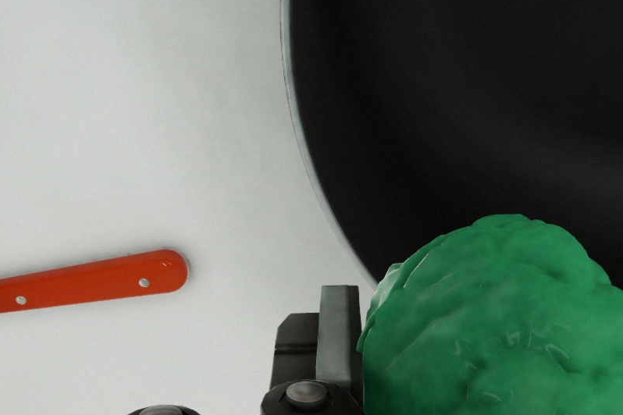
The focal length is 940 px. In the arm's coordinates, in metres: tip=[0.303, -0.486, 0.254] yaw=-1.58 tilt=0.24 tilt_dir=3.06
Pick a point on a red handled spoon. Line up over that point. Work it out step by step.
Red handled spoon: at (71, 280)
Spot straight below the gripper: (440, 0)
Offset right in the picture: about -0.133 m
Offset up in the picture: about -0.109 m
Picture right, in the arm's axes = (cos(yaw), sin(yaw)) = (cos(-1.58), sin(-1.58)) = (-0.009, -1.000)
Picture up, in the arm's axes = (-sin(yaw), cos(yaw)) = (1.000, -0.009)
Move = offset right * picture right + offset up * picture up = -0.133 * (-0.009, -1.000) + (-0.109) * (1.000, -0.009) = (-0.108, 0.134) m
Goal = tip + move = (0.303, -0.486) + (-0.108, 0.134) = (0.195, -0.352) m
Length of the move = sqrt((-0.108)^2 + 0.134^2) = 0.172 m
Lined up to begin with (within 0.02 m)? 0.172 >= 0.02, so no
